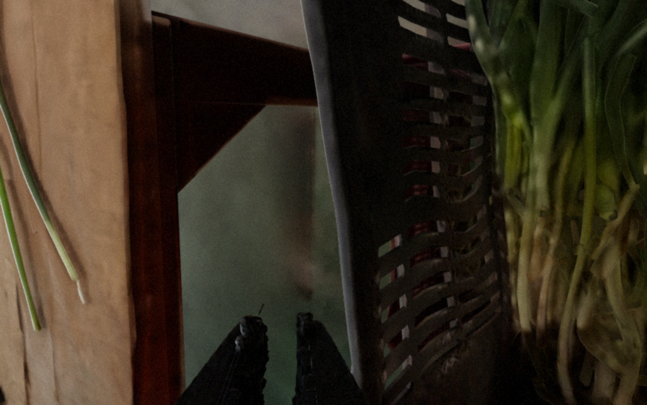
What's the length of the vector from pixel (2,73) to the spring onion leaf seen at (19,261)?
approx 8.6 in

The spring onion leaf seen at (19,261) or the large plastic crate seen at (364,155), farther from camera?
Looks like the spring onion leaf.

Is pixel (132,335) nearer the camera than pixel (536,228) is?
nope

How much distance separates the camera from pixel (2,73)?
It's roughly 22.9 in from the lens.

Who is nearer to the camera, pixel (497,292) or pixel (442,352)?
Pixel (442,352), by the look of it.

Taking depth into account, what's the distance between pixel (432,292) and the large plastic crate seen at (364,155)?
roughly 4.5 in

How far does pixel (536,228) sit from pixel (442,352)?
Straight line: 4.5 in.

